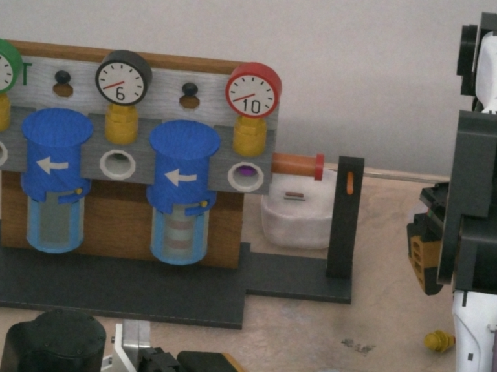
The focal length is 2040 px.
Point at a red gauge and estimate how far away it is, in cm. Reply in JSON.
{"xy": [244, 95], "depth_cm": 180.8}
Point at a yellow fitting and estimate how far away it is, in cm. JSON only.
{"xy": [437, 339], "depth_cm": 189.1}
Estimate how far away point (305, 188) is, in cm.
204.8
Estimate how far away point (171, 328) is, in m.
1.904
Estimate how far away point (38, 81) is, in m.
1.861
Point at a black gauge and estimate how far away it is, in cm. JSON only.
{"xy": [134, 77], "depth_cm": 180.1}
